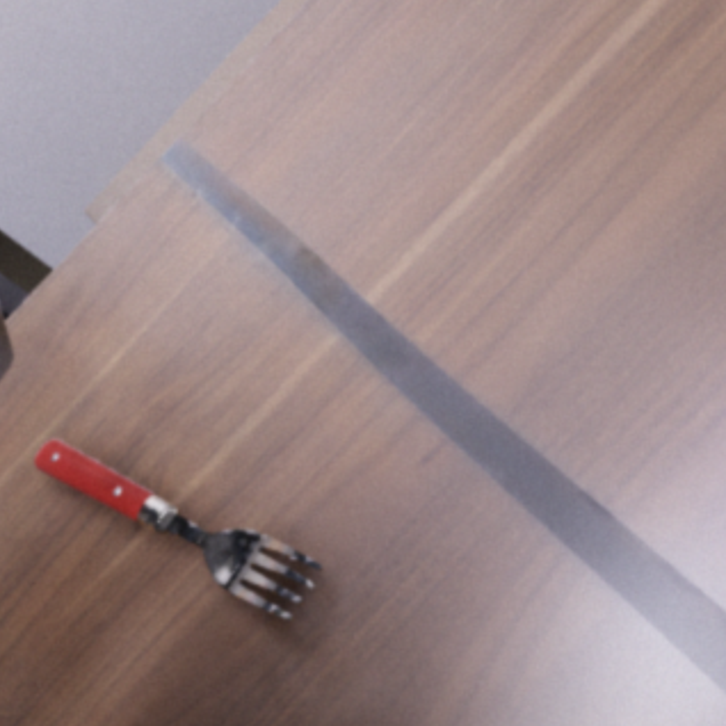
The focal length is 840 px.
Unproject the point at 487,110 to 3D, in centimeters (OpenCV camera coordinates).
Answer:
(5.7, -11.3, 38.9)

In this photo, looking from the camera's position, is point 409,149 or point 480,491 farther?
point 409,149

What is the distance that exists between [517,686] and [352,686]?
0.059 metres

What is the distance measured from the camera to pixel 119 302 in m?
0.465

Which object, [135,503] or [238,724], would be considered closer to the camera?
[238,724]

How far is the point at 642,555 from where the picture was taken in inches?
9.75

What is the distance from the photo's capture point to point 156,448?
389 millimetres

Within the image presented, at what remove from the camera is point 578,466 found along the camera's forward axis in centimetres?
27.4

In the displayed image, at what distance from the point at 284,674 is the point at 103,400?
0.632 feet

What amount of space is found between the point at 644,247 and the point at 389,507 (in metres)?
0.133

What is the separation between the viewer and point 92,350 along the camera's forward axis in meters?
0.456

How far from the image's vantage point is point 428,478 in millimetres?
303

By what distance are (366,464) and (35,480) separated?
0.195 m

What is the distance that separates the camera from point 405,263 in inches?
14.43

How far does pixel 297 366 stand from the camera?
369mm

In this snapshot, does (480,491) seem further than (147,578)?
No

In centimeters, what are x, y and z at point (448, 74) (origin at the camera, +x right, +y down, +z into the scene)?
(4.2, -13.8, 41.8)
